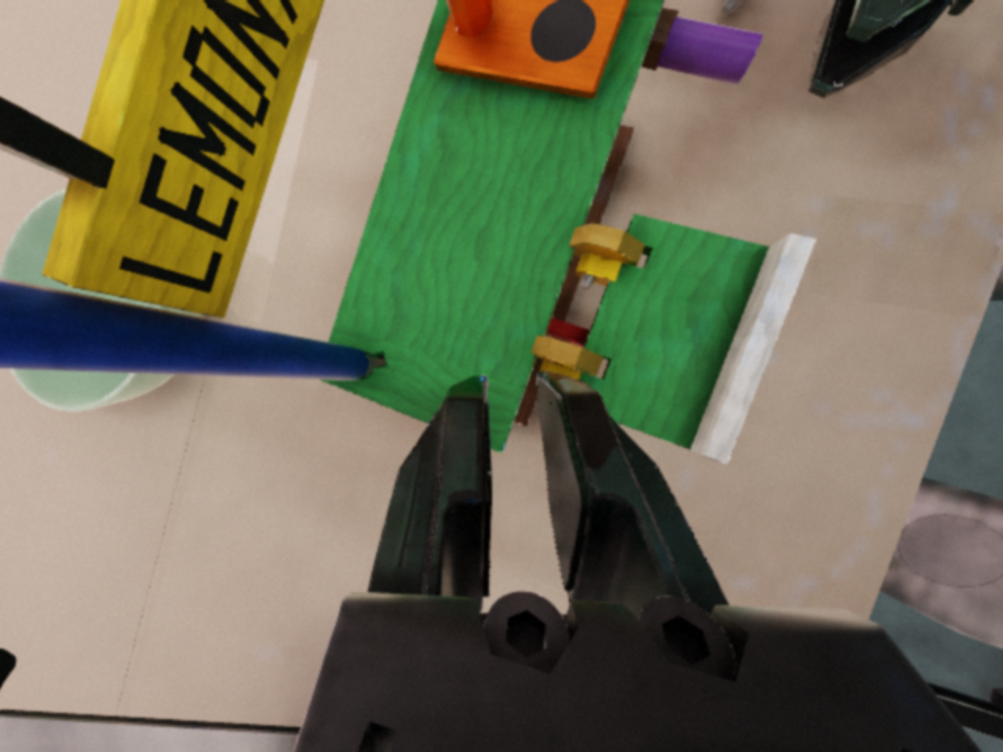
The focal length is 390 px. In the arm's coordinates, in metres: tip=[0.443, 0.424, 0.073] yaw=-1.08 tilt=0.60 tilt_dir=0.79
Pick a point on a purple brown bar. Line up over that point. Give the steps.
Purple brown bar: pixel (685, 46)
Spot straight below the gripper: (525, 380)
Error right in the picture ~ 0.055 m
Error up in the picture ~ 0.119 m
Picture right, in the arm's axes = (cos(yaw), sin(yaw)) = (cos(-1.08), sin(-1.08)) = (0.471, -0.882)
Picture up, in the arm's axes = (-sin(yaw), cos(yaw)) = (0.882, 0.471)
Move = error right * picture right + error up * picture up = 0.055 * (0.471, -0.882) + 0.119 * (0.882, 0.471) = (0.131, 0.008) m
New position = tip + move = (0.443, 0.424) + (0.131, 0.008) = (0.574, 0.432) m
Length of the move = sqrt(0.131**2 + 0.008**2) = 0.131 m
Lined up to begin with (within 0.02 m)? 0.131 >= 0.02, so no
